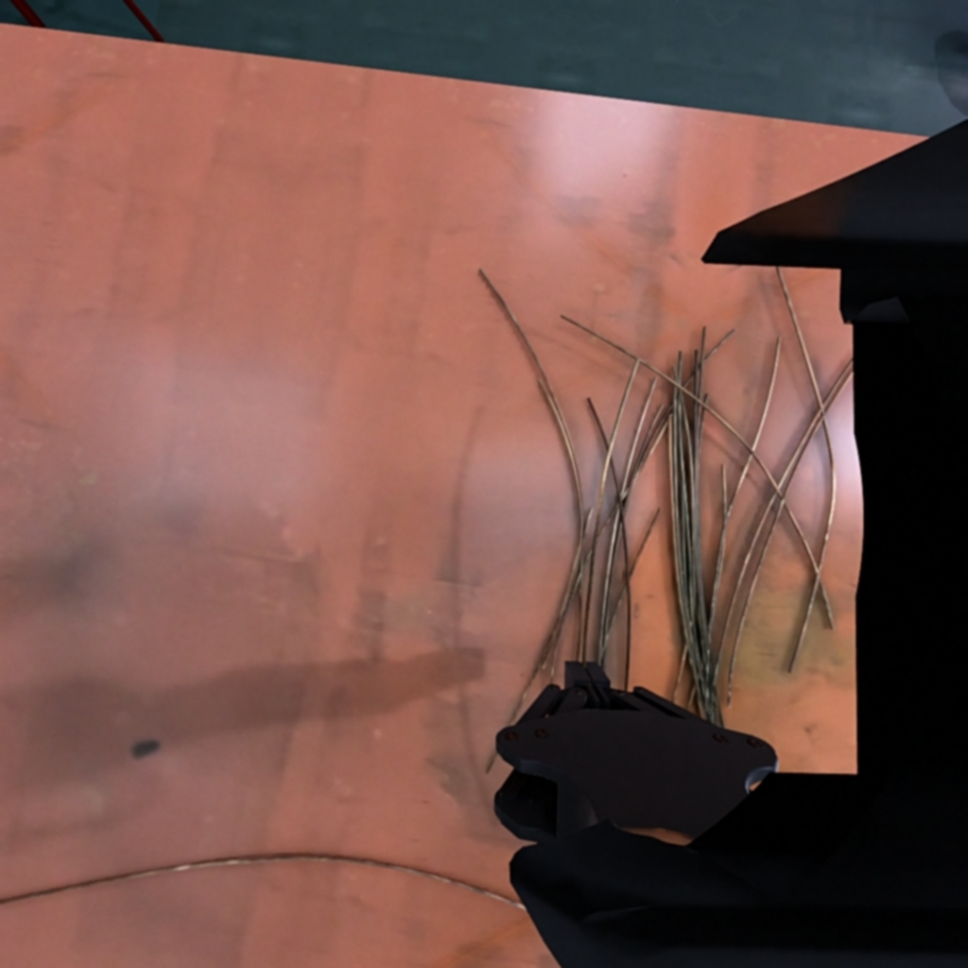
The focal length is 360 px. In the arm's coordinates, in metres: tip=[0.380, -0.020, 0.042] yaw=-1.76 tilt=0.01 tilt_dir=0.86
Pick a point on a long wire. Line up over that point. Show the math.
Long wire: at (345, 858)
Where the gripper would land: (563, 646)
Gap right in the image: about -0.126 m
Gap up in the image: about -0.128 m
Image right, in the arm's axes = (cos(yaw), sin(yaw)) = (cos(-1.76), sin(-1.76)) = (-0.188, -0.982)
Image up, in the arm's axes = (-sin(yaw), cos(yaw)) = (0.982, -0.188)
Move = gap right * image right + gap up * image up = -0.126 * (-0.188, -0.982) + (-0.128) * (0.982, -0.188) = (-0.102, 0.148) m
Target = tip + move = (0.380, -0.020) + (-0.102, 0.148) = (0.278, 0.128) m
Distance to move = sqrt((-0.102)^2 + 0.148^2) = 0.180 m
Lined up before moving (within 0.02 m)? 0.180 >= 0.02, so no
